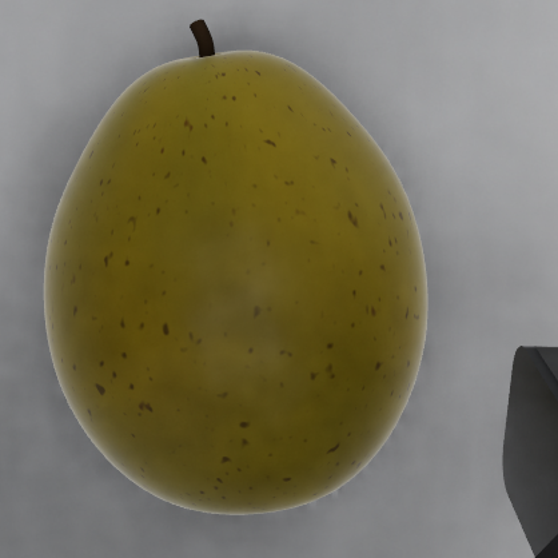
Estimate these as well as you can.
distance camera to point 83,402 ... 14.7 cm.
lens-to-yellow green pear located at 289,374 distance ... 13.5 cm.
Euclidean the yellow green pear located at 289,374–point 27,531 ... 9.7 cm.
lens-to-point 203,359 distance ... 13.4 cm.
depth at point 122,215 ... 13.7 cm.
